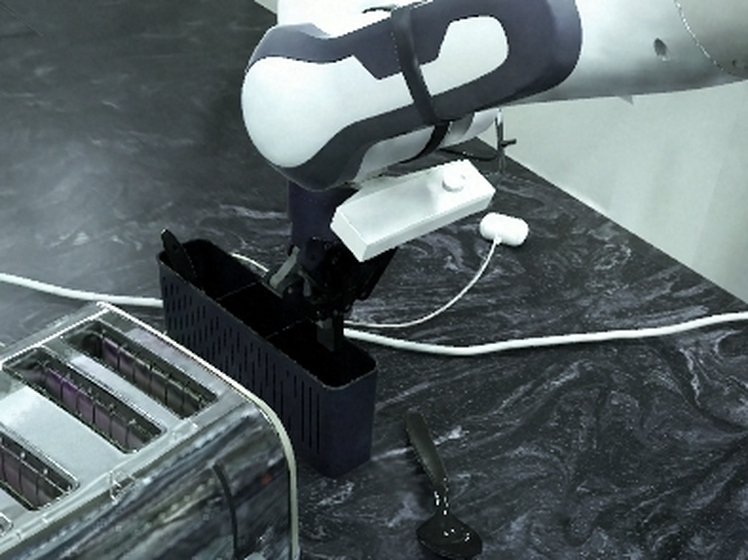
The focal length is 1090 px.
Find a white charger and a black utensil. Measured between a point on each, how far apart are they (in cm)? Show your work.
White charger: pixel (515, 226), depth ≈ 134.9 cm
Black utensil: pixel (445, 538), depth ≈ 95.3 cm
Offset across the image ≈ 33.5 cm
Depth offset = 134.9 - 95.3 = 39.6 cm
Total distance = √(offset across the image² + depth offset²) = √(33.5² + 39.6²) = 51.9 cm
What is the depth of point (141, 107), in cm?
148.4
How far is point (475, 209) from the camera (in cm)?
84.1
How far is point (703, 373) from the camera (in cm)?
120.7
